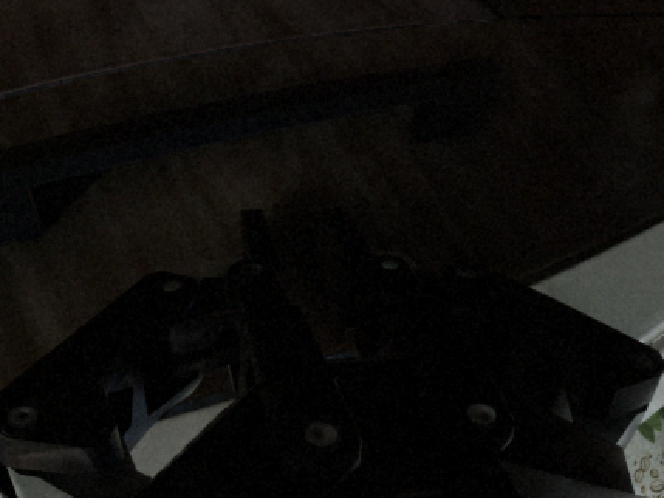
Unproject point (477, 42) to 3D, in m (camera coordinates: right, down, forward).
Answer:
(0.084, -0.111, 0.287)

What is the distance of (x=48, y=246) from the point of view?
0.538ft

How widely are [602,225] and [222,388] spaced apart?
0.171m

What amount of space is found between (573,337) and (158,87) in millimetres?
186

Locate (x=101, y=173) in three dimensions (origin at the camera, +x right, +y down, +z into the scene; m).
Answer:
(-0.082, -0.027, 0.186)

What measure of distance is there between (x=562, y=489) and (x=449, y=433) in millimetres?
33

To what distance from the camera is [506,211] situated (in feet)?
0.701

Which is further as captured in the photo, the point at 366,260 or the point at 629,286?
the point at 629,286

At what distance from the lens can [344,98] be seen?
0.183 metres

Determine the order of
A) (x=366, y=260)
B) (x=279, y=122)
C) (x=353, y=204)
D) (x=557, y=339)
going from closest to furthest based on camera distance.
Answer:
(x=557, y=339), (x=366, y=260), (x=279, y=122), (x=353, y=204)

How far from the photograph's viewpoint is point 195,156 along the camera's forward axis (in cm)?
19.9

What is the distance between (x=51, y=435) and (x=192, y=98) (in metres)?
0.173

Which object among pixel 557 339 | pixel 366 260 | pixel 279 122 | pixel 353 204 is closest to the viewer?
pixel 557 339

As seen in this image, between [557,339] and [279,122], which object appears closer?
[557,339]

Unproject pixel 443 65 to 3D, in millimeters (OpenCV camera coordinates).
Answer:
(45, -70, 205)

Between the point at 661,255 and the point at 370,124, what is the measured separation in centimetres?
14.1

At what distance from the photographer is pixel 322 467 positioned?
0.233ft

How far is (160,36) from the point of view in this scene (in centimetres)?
24.3

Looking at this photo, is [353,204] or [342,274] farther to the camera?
[353,204]

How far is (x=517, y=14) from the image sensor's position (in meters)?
0.320

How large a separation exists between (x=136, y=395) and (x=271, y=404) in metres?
0.037

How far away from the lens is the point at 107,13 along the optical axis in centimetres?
24.8

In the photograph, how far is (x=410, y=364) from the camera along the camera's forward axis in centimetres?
9.9
